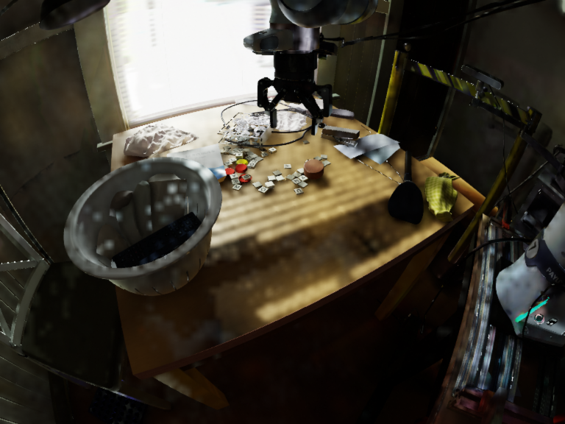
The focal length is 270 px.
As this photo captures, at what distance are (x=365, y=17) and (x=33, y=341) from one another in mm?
1133

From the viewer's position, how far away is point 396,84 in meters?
1.16

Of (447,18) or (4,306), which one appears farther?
(447,18)

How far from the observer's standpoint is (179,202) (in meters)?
0.46

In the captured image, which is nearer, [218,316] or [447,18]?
[218,316]

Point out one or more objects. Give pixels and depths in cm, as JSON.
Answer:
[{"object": "yellow checkered cloth", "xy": [443, 197], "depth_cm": 59.6}, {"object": "spatula", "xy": [404, 205], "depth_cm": 60.8}, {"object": "yellow barrier post", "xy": [390, 96], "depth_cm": 121.6}]

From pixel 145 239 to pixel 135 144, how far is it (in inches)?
18.20

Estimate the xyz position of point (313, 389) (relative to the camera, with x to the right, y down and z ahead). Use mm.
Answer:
(127, 717, 927)

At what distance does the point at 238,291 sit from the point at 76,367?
549 millimetres

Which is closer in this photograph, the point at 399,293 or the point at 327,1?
the point at 327,1

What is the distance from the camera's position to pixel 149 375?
1.131 feet

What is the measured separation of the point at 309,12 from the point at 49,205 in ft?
4.27

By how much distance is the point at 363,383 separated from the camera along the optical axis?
93.8 centimetres

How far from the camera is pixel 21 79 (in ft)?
1.84

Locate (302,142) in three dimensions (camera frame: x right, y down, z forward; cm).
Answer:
(6.4, -21.9, 82.8)

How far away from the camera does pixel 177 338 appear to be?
0.38 meters

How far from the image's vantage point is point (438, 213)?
22.76 inches

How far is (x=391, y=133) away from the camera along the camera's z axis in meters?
1.84
